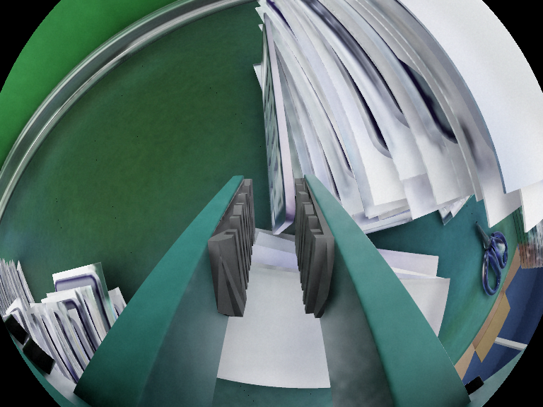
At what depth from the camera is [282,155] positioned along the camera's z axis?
0.249 feet

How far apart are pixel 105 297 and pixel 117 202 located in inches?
3.56

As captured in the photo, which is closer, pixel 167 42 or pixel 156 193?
pixel 156 193

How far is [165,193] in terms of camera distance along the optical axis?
0.504ft

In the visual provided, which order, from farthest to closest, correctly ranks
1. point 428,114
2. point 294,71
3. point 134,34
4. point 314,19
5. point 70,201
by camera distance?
point 134,34
point 70,201
point 294,71
point 314,19
point 428,114

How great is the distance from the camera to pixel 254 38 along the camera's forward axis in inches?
7.76

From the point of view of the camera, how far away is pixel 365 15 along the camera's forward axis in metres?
0.05

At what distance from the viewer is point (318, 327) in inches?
4.20

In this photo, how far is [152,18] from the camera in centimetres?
17.4

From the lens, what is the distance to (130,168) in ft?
0.52

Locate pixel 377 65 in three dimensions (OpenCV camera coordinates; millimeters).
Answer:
(33, -43, 47)

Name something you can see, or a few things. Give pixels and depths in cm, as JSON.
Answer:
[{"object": "dark blue handled scissors", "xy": [495, 245], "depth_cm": 13.7}, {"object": "flat rectangular panel", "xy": [285, 179], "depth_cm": 7.4}]

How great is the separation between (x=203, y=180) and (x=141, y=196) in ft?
0.20

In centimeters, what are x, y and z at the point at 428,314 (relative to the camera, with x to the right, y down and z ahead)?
(12.2, 8.7, 10.6)

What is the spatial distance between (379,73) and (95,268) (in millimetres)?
195

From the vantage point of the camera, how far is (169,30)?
7.97 inches

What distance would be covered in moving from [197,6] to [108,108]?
22.2cm

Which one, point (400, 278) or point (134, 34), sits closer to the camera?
point (400, 278)
